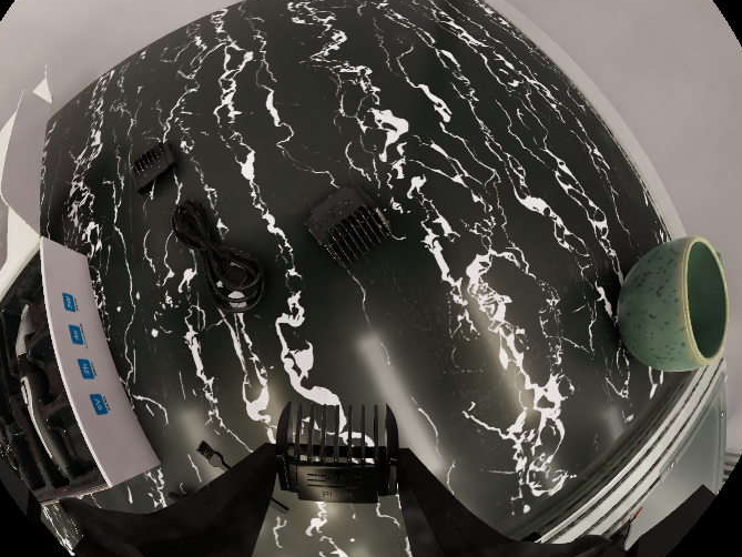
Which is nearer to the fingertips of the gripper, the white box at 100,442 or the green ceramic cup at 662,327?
white box
